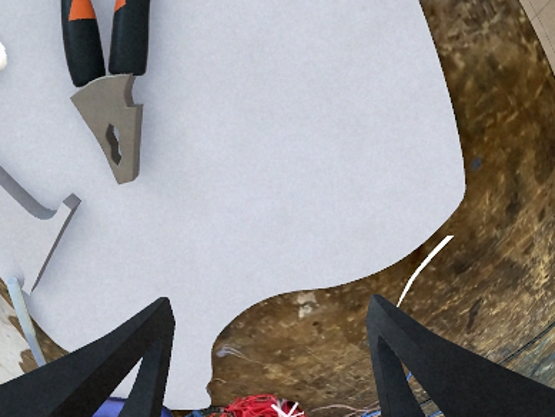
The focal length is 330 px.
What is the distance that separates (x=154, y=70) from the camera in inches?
6.02

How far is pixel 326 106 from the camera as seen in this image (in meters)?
0.166

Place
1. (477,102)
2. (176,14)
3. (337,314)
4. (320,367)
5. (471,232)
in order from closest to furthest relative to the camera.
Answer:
1. (176,14)
2. (477,102)
3. (471,232)
4. (337,314)
5. (320,367)

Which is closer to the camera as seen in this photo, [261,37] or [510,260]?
[261,37]

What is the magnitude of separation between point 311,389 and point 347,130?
0.839ft

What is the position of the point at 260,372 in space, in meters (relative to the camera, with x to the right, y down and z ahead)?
(-0.015, 0.152, 0.277)

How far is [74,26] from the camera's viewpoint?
0.400ft

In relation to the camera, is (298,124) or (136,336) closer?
(136,336)

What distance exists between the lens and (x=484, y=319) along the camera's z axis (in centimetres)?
26.6

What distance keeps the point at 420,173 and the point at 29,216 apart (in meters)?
0.254

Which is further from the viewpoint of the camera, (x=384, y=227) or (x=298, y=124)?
(x=384, y=227)

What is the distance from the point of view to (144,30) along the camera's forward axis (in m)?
0.132

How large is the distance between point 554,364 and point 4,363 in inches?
32.00

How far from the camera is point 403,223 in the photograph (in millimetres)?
201

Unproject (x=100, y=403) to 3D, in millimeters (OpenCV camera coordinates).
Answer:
(-39, 45, 58)

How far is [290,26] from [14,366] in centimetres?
49.2

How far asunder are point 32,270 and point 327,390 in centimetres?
29.0

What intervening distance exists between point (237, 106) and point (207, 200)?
58 mm

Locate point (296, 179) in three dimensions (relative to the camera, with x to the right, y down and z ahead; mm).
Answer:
(11, -17, 184)

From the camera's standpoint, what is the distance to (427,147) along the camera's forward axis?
17.8 cm

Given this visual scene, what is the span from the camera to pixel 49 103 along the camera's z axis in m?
0.156

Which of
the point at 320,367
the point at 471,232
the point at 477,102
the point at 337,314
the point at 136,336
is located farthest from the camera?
the point at 320,367

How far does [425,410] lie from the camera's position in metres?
0.346
